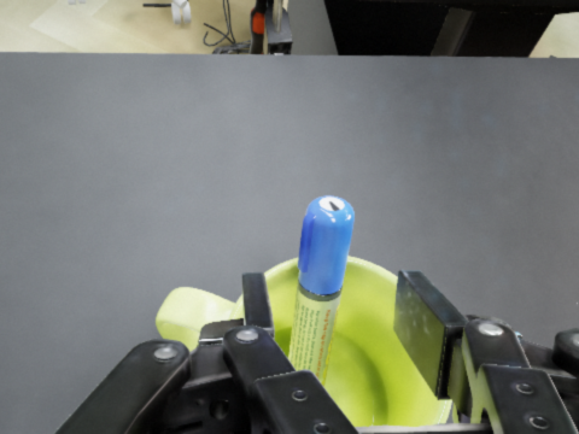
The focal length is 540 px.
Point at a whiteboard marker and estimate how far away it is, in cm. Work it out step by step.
Pixel: (309, 328)
Edges: (292, 328), (334, 335)
Span in pixels = sqrt((334 - 292)^2 + (335 - 328)^2) = 43 px
True span: about 1.7 cm
Distance from the camera = focal length * true span / span in pixels = 540 * 1.7 / 43 = 21.3 cm
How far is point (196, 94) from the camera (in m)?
0.389
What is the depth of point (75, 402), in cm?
28.2
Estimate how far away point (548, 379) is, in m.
0.098
